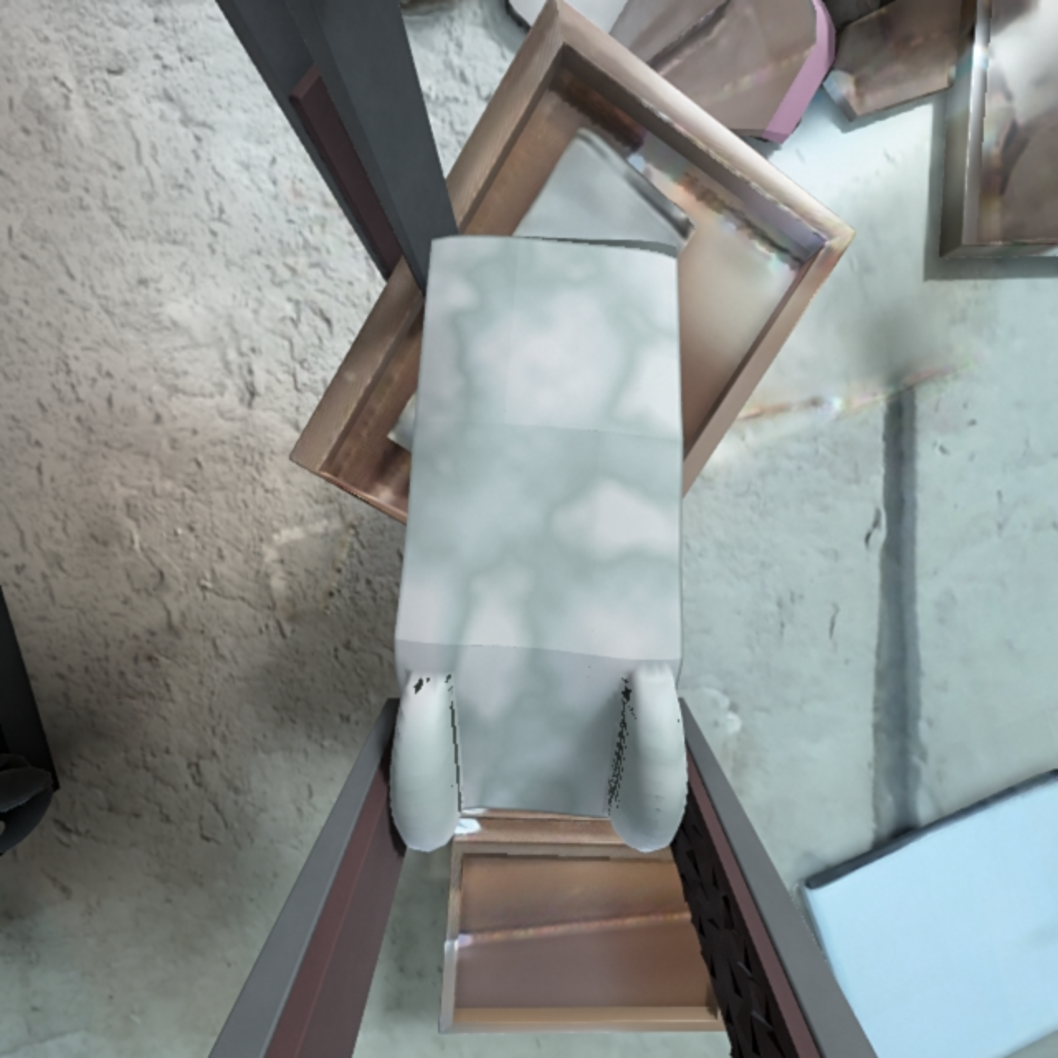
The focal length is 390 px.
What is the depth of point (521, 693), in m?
0.07
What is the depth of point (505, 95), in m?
0.13
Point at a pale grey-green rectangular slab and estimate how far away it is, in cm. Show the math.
Location: (518, 379)
Edges: (538, 236), (538, 811)
Span in pixels = 811 - 236 = 575 px
Physical span ≈ 11.4 cm
Distance from the camera = focal length × physical span / span in pixels = 390 × 11.4 / 575 = 7.7 cm
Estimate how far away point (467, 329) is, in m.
0.07
